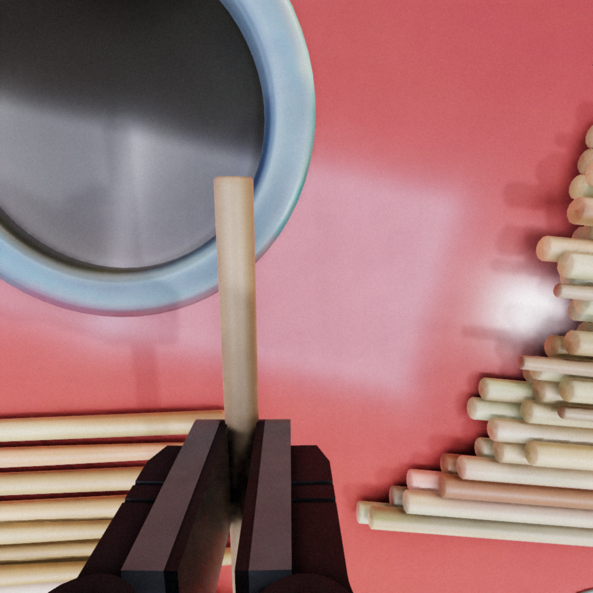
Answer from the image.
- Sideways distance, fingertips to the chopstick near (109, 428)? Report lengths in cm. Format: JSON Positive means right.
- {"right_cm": -5.2}
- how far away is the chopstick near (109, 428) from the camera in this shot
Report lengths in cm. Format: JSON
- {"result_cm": 13.7}
